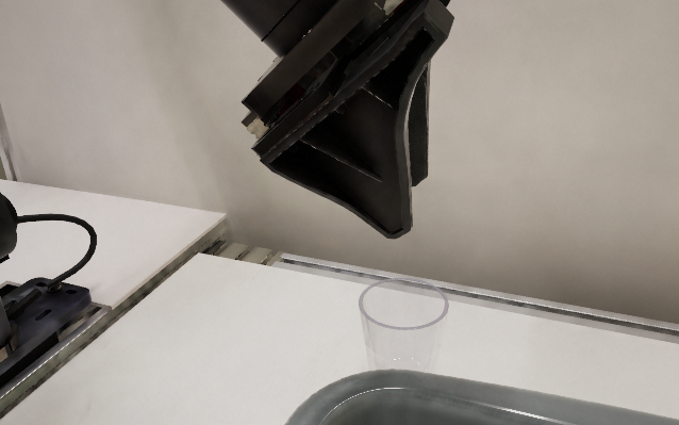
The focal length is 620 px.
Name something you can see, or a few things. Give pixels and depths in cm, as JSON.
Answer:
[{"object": "clear cup", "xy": [418, 317], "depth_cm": 47.7}]

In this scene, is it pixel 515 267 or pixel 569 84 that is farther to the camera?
pixel 515 267

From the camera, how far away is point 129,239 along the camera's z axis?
67.7 cm

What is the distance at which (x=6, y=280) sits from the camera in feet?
2.003

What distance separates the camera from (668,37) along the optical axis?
478mm

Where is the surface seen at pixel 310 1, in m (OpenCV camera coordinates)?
(-0.011, -0.082, 0.238)

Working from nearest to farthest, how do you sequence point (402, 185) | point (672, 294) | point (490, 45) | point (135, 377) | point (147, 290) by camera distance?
point (402, 185) < point (135, 377) < point (490, 45) < point (672, 294) < point (147, 290)

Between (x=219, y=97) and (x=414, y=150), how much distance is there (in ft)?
1.263

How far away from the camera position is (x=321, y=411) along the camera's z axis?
0.243 metres

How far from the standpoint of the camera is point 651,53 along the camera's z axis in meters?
0.488

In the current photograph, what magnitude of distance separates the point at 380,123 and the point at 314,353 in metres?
0.295

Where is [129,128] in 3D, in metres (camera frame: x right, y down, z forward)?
(-0.247, -0.099, 0.725)

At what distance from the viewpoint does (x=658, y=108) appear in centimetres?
50.3

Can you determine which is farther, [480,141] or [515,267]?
[515,267]

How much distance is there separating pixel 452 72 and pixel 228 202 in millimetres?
305

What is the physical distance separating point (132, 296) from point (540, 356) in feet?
1.230

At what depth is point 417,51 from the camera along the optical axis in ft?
0.780

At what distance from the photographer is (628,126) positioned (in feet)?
1.697
